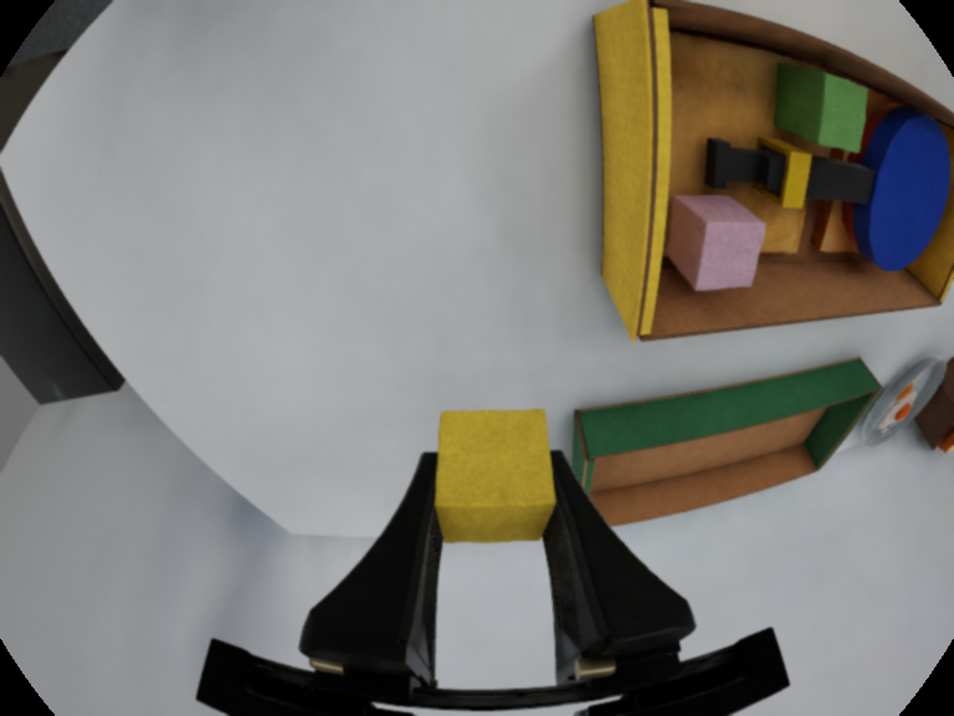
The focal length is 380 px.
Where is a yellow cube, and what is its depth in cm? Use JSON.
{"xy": [485, 455], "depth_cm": 11.1}
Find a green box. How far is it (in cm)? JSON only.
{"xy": [652, 469], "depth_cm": 34.8}
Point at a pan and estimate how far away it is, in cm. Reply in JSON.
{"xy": [748, 163], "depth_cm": 12.8}
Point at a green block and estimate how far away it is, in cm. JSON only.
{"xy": [819, 117], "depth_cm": 9.0}
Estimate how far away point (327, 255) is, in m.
0.194
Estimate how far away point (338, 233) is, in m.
0.185
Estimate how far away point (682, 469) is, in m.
0.353
